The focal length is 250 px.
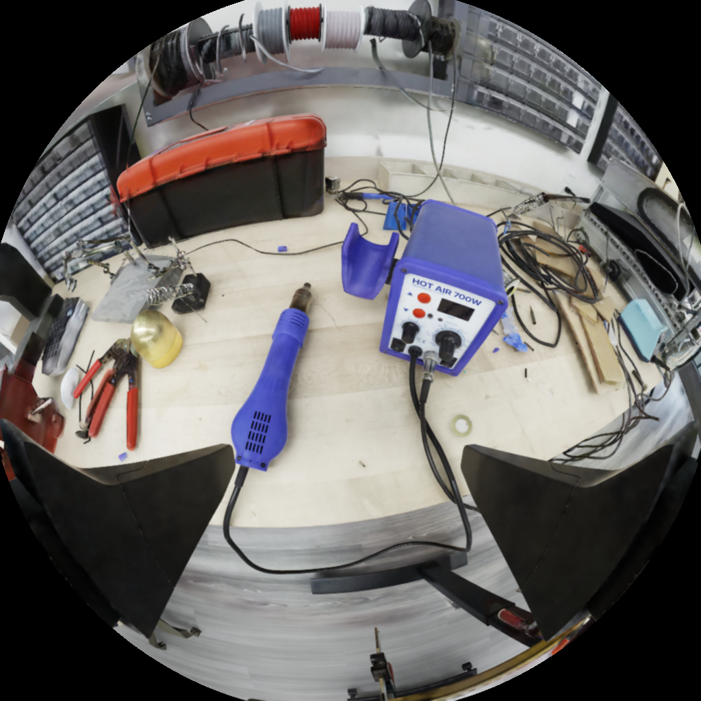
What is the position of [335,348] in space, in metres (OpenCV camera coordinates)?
(-0.019, -0.002, 0.304)

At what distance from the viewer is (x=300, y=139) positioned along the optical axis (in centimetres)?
32.8

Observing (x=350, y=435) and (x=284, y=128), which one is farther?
(x=284, y=128)

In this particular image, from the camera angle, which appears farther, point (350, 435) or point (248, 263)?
point (248, 263)

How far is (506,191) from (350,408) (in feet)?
2.382

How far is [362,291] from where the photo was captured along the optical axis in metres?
0.256

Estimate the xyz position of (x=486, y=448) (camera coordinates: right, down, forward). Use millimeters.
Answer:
(47, 34, 74)

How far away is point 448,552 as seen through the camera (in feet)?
2.740

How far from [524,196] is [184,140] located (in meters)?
0.892

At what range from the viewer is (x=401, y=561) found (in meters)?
0.824

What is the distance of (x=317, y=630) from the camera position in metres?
0.614

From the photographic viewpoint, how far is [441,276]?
18.0 centimetres

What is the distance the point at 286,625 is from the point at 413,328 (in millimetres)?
1361

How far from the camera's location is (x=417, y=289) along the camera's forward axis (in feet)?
0.669

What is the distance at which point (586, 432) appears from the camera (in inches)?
9.38

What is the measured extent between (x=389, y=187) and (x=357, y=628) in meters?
1.640

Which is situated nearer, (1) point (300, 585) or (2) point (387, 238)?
(2) point (387, 238)
